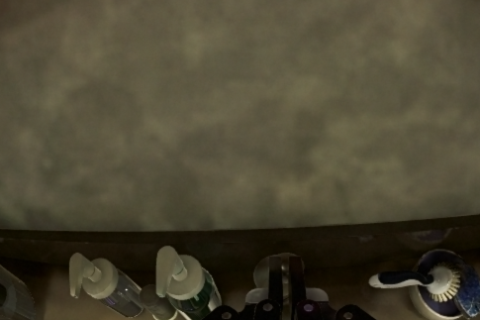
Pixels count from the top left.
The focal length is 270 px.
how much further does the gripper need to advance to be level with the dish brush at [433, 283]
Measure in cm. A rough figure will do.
Only counting the approach direction, the dish brush at [433, 283] is forward of the fingertip plane by 14 cm.
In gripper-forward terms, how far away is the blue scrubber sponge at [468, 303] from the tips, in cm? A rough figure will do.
Counting only the direction the gripper points, the blue scrubber sponge at [468, 303] is ahead of the jaw tips by 9 cm.
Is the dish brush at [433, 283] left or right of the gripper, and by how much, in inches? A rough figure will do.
The arm's lateral step to align the jaws with the dish brush at [433, 283] is 10 in right.
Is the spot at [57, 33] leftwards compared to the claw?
Yep
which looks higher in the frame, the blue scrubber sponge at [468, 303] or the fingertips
In the frame, the fingertips appear higher than the blue scrubber sponge at [468, 303].
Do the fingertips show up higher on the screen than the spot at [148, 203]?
Nope.
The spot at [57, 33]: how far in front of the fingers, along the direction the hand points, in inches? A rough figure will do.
The spot at [57, 33] lies ahead of the gripper tips, along the gripper axis, by 2 in.
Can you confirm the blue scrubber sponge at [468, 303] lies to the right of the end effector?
Yep
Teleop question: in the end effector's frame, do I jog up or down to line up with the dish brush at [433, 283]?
In the gripper's frame, pointing straight at the dish brush at [433, 283] requires the gripper to move down.
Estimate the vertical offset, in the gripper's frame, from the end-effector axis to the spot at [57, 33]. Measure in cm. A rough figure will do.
The gripper's vertical error to the spot at [57, 33], expressed in its own frame, is 17 cm up.
